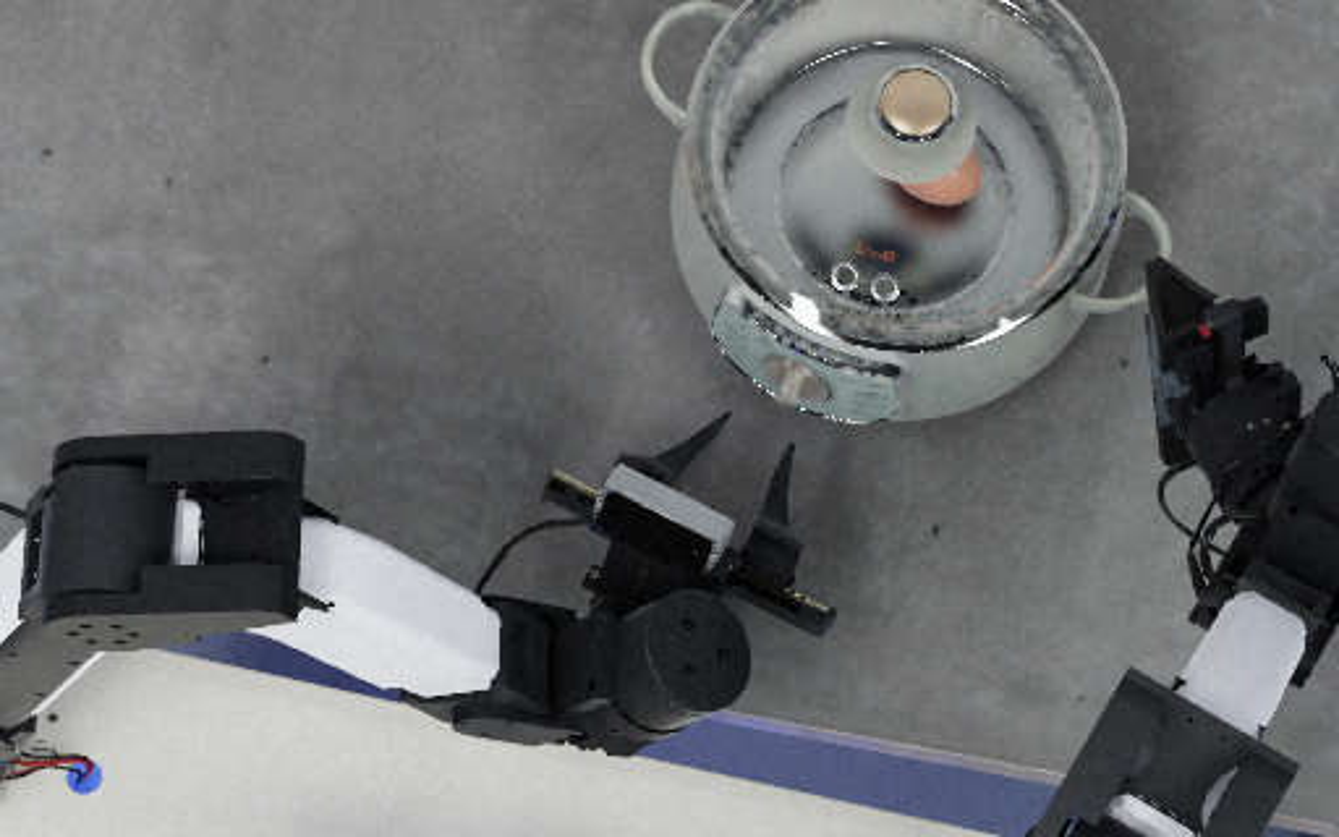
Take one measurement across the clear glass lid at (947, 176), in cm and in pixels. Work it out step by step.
Real span ≈ 23.3 cm
Edge pixels: (688, 176), (1123, 176)
Span in pixels = 1123 - 688 = 435 px
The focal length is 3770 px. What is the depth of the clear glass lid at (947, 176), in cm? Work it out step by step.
Depth = focal length × real span / span in pixels = 3770 × 23.3 / 435 = 201.9 cm
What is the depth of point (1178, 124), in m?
2.179
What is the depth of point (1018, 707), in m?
2.070
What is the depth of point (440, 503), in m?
2.099
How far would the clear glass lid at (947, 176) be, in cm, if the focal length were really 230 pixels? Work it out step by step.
Depth = focal length × real span / span in pixels = 230 × 23.3 / 435 = 12.3 cm
